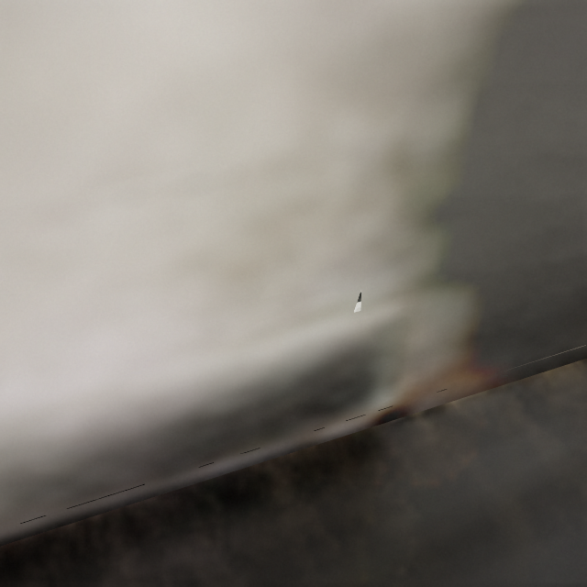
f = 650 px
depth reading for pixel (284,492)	2.12m.
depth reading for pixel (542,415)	2.29m.
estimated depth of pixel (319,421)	2.15m.
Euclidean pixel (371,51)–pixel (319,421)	1.23m.
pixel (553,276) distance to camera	2.06m.
